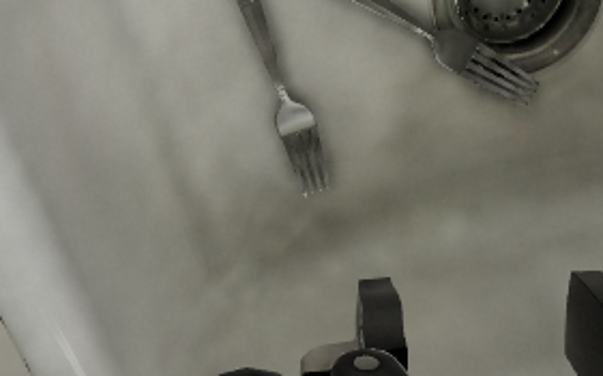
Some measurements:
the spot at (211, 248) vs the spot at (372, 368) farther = spot at (211, 248)
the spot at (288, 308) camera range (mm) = 522
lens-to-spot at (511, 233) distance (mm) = 513
